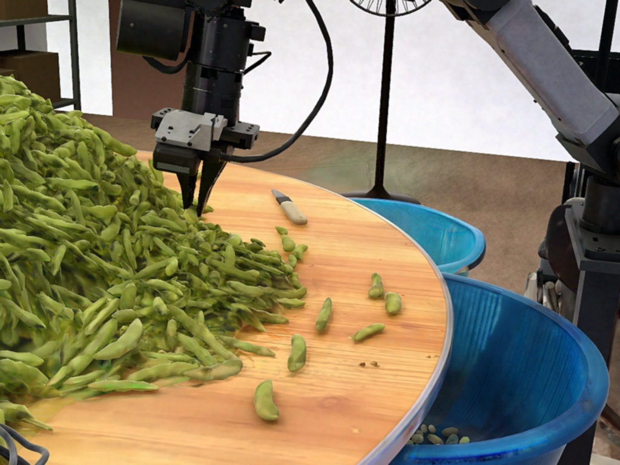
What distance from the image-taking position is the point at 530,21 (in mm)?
870

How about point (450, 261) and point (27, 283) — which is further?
point (450, 261)

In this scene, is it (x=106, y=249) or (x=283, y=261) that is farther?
(x=283, y=261)

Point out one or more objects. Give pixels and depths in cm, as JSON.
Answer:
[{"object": "green pod", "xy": [240, 273], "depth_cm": 77.6}]

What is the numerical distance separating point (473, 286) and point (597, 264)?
0.145m

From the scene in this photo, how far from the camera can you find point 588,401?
2.404 ft

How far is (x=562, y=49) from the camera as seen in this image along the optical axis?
0.894 m

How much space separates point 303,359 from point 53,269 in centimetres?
22.0

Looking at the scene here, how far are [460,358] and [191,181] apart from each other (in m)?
0.397

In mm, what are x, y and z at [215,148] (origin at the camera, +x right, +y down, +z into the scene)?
(-93, -83, 816)

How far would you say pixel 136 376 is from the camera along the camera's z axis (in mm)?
648

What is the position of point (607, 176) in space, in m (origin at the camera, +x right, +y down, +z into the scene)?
(0.349, -0.066, 0.972)

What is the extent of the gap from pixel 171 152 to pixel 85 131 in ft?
0.577

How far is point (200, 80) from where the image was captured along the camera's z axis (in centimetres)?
80.6

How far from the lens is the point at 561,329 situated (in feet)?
2.902

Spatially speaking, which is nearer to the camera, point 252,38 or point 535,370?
point 252,38

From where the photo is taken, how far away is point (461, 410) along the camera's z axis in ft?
3.219

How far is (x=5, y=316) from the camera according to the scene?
0.646 metres
